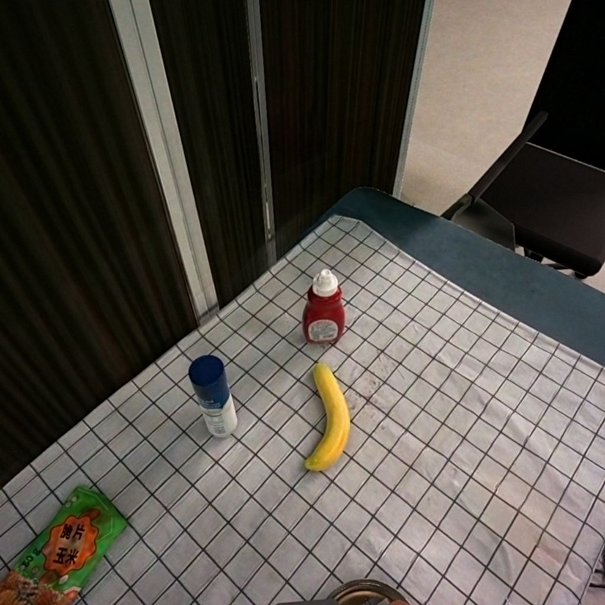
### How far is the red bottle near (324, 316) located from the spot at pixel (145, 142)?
38.0 centimetres

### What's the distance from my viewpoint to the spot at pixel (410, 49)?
128.8 centimetres

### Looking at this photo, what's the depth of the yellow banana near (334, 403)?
78.8 centimetres

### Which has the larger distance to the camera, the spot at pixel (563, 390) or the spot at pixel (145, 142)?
the spot at pixel (563, 390)

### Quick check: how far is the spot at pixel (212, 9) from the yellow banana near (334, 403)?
67.8 centimetres

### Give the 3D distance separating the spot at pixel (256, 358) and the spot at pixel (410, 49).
93.0 centimetres

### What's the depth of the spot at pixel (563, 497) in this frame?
72.5 centimetres

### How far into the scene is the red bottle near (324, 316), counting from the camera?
82.3 centimetres

